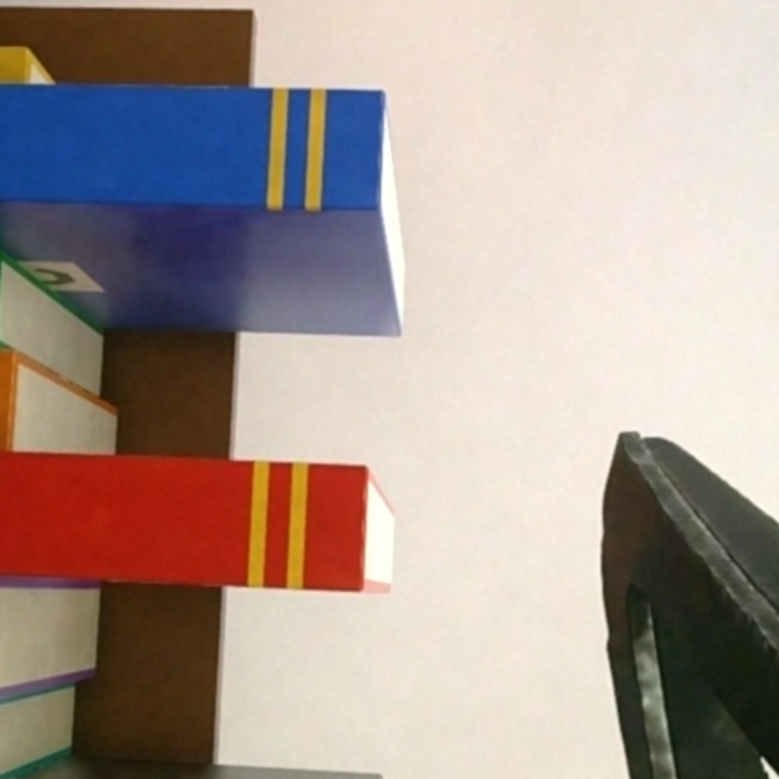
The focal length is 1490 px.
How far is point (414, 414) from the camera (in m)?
0.690
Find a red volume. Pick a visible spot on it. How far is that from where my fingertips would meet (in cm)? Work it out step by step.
Where the fingertips would meet: pixel (218, 494), depth ≈ 14.6 cm
Red volume: pixel (60, 509), depth ≈ 30.7 cm
Forward = object depth − fingertip depth = 30.7 − 14.6 = 16.1 cm
Right of the fingertips ≈ -4.3 cm
Down from the fingertips ≈ 1.0 cm
Total distance = √(forward² + right² + down²) = √(16.1² + (-4.3)² + 1.0²) = 16.7 cm
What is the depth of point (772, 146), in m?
0.697
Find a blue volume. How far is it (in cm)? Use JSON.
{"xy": [225, 171], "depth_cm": 31.2}
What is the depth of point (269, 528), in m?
0.303
